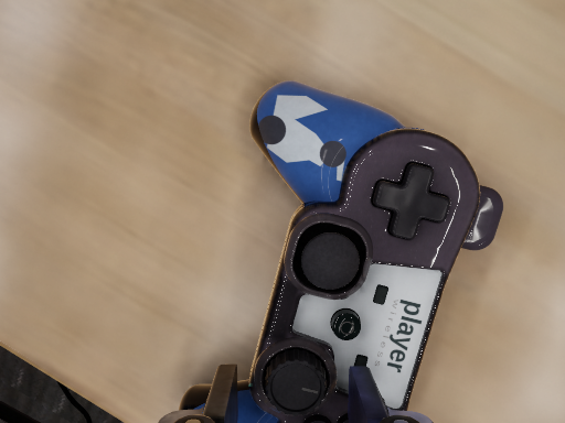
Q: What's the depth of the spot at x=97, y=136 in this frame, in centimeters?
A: Roughly 23.6 cm from the viewpoint.
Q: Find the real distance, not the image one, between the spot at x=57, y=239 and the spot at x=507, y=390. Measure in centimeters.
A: Roughly 20.0 cm in a straight line.
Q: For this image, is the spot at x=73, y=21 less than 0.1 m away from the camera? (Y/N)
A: N.
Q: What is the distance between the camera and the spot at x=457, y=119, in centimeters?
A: The spot at x=457, y=119 sits about 22.3 cm away.
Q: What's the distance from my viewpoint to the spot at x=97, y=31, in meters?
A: Depth: 0.231 m.
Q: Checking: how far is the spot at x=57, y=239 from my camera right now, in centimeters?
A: It's 24.3 cm away.
